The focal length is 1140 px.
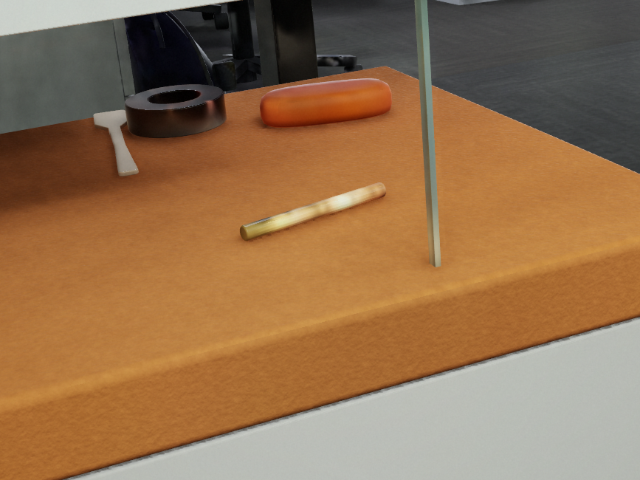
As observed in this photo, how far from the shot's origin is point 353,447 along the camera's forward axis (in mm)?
490

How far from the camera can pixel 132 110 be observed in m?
0.739

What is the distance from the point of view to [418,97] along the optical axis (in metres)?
0.776

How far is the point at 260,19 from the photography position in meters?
1.246

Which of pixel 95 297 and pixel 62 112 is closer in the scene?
pixel 95 297

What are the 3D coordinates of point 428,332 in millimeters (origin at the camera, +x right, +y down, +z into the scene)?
(46, 40, 486)

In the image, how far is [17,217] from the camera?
24.28 inches

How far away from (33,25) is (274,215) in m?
0.159

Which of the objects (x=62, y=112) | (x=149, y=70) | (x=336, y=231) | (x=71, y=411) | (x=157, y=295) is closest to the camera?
(x=71, y=411)

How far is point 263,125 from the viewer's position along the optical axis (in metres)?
0.744

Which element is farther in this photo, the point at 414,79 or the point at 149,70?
the point at 149,70

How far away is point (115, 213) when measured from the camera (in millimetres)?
609

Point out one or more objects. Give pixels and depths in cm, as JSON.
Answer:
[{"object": "pen", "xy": [299, 218], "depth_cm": 56.5}, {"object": "white utensil", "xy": [105, 122], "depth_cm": 77.3}]

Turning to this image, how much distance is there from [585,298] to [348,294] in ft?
0.364

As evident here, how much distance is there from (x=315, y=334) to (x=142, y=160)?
0.267 meters

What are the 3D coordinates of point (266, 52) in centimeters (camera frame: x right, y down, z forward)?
(-5.8, -20.5, 124.6)

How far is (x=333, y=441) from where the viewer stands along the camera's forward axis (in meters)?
0.485

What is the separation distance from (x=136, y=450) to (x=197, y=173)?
24.2cm
